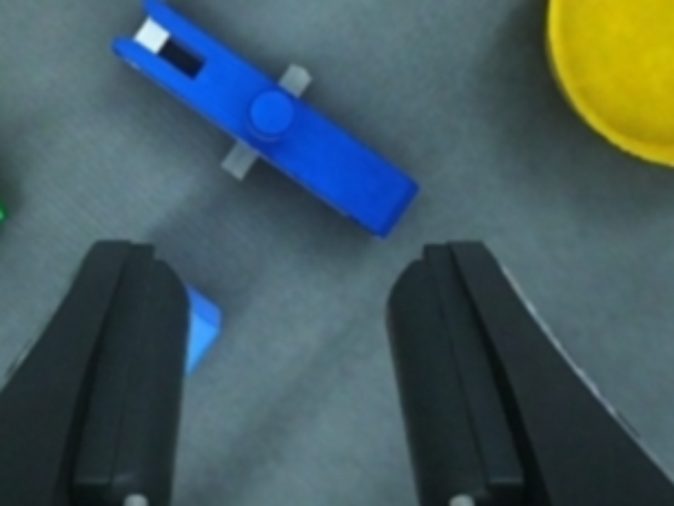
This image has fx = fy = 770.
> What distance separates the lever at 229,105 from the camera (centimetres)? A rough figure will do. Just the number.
23
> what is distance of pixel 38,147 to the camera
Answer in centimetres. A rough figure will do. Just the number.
24
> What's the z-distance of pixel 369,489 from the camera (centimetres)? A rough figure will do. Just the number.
26
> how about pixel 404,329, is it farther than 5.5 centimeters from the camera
yes
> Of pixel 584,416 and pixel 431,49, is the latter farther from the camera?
yes
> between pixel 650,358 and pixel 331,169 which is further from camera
pixel 650,358
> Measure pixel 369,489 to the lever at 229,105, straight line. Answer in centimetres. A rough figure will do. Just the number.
13
